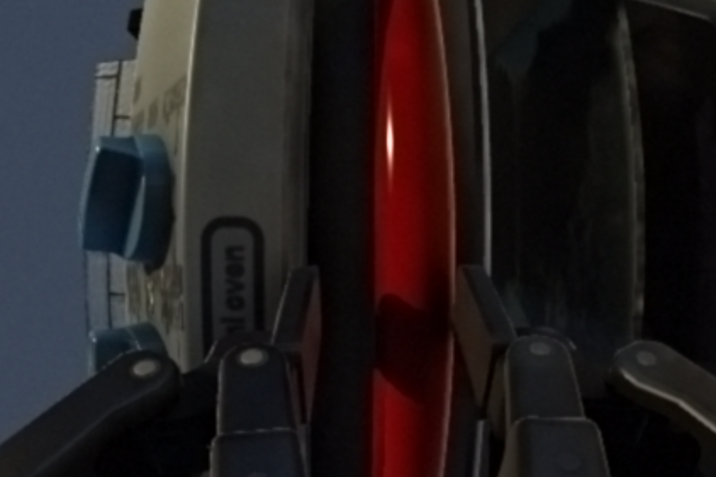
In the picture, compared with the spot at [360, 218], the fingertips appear lower.
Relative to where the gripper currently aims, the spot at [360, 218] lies 0.7 cm to the left and 0.8 cm up.
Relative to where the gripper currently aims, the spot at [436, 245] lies 1.4 cm to the right and 1.1 cm up.
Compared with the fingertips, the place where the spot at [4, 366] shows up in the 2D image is lower.
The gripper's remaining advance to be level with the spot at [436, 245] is 0.5 cm.
